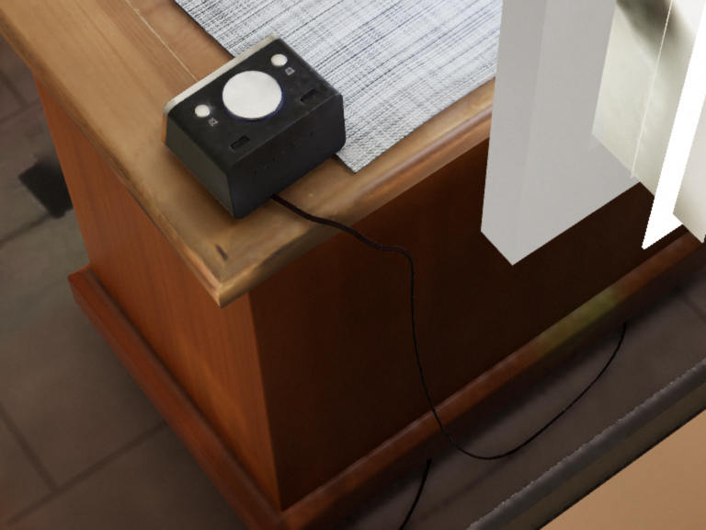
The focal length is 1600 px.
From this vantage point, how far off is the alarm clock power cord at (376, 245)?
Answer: 1.108 m
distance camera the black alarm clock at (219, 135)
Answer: 1.046 m
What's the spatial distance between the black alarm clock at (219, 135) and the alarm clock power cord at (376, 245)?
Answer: 0.140 m
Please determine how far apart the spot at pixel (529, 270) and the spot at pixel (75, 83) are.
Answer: 0.519 m
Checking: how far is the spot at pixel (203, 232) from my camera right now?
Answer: 1.083 m
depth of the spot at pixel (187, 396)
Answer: 1.605 m
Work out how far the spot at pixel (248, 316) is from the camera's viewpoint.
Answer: 1.220 m
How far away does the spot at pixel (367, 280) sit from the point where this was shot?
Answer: 1.291 m
